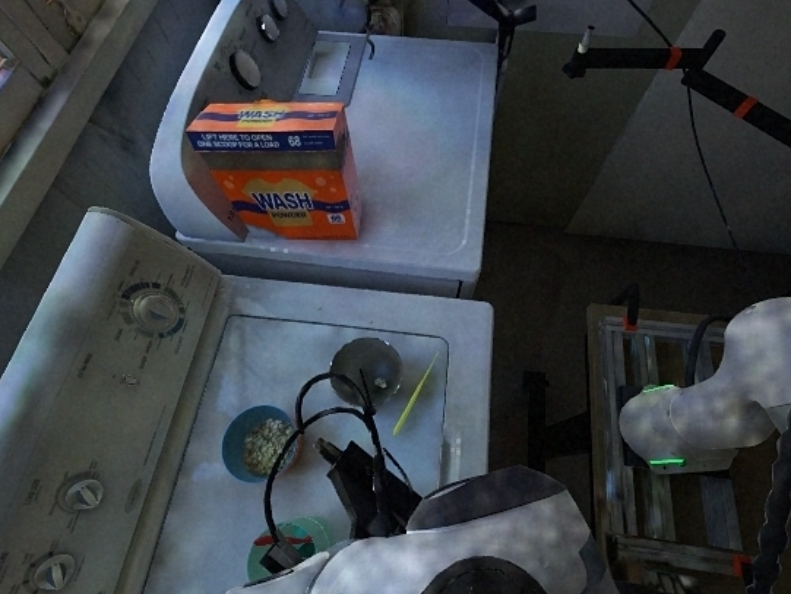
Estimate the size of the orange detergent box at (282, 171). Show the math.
Physical span ≈ 24.9 cm
Edges: (209, 171), (356, 171)
Apparent span = 356 - 209 = 147 px
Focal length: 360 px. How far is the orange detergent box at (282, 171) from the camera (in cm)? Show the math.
Depth = focal length × physical span / apparent span = 360 × 24.9 / 147 = 61.0 cm
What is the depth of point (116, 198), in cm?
80.9
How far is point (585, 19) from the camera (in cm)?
103.2
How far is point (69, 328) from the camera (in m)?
0.512
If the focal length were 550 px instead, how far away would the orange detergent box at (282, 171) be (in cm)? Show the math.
Depth = focal length × physical span / apparent span = 550 × 24.9 / 147 = 93.2 cm
